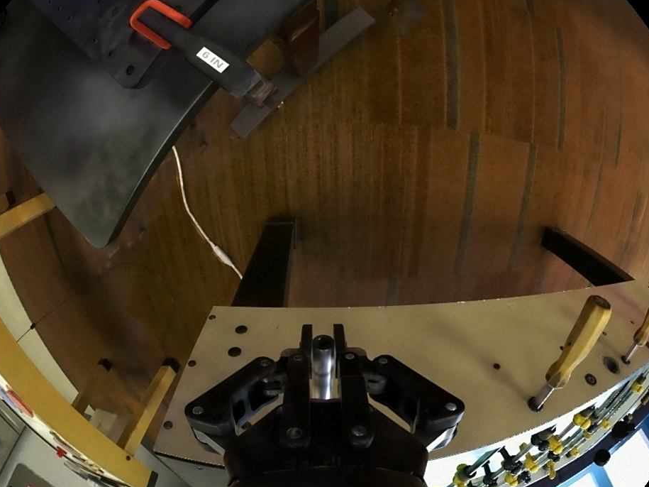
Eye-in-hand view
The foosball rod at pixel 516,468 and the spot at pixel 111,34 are 91.2 centimeters apart.
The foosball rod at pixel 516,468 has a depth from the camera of 36.2 centimeters.
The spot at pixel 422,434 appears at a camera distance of 9.6 centimeters.
